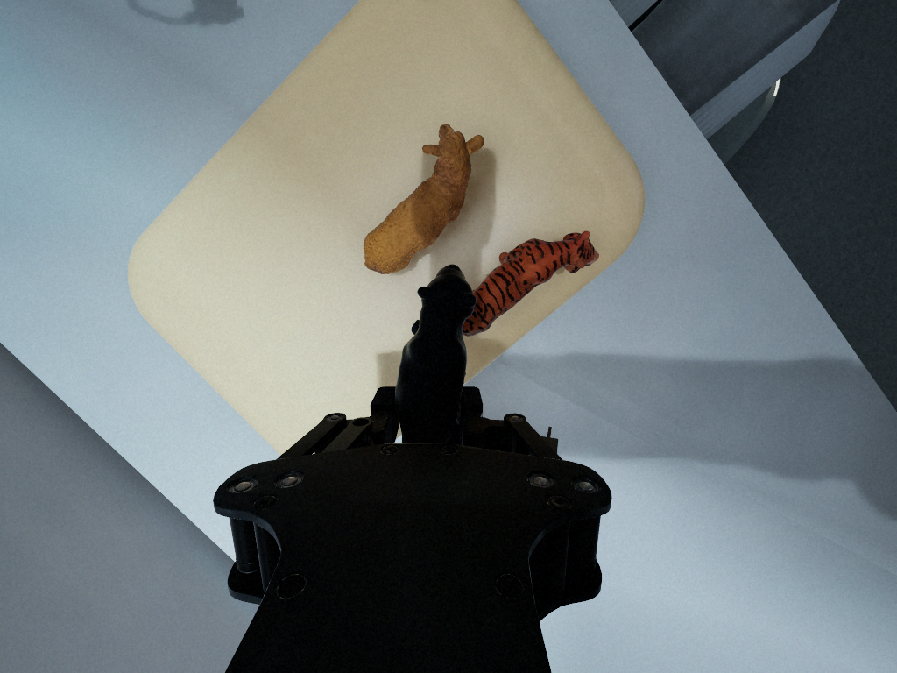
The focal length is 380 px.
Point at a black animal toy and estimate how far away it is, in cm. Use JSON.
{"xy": [434, 386], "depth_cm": 13.5}
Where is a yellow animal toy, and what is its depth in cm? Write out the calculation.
Location: (453, 160)
Opposite edges: (382, 274), (465, 142)
Apparent size = √((465 - 382)² + (274 - 142)²) = 156 px
True size ≈ 7.9 cm
Depth = focal length · true size / apparent size = 380 · 7.9 / 156 = 19.2 cm
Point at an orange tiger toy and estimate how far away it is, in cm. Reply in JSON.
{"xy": [512, 286], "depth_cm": 20.5}
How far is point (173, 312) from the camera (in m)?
0.27
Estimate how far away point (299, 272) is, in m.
0.26
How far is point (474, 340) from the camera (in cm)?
26.2
